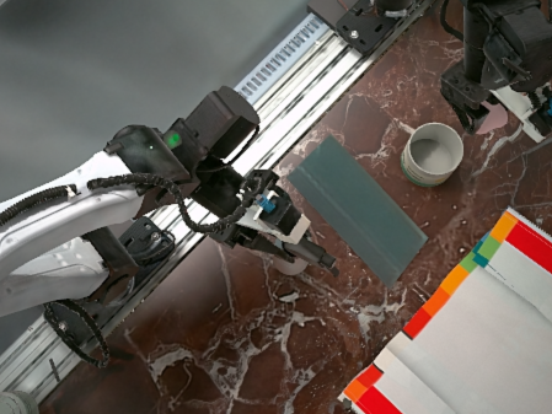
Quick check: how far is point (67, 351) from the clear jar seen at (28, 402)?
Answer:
~8.2 cm
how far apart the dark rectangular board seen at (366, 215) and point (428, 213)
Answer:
They're about 9.1 cm apart.
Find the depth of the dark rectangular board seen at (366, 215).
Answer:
Around 97.0 cm.
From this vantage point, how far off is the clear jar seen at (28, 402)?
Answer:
It's about 89.3 cm away.
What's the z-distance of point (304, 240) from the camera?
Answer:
77.1 cm or so.
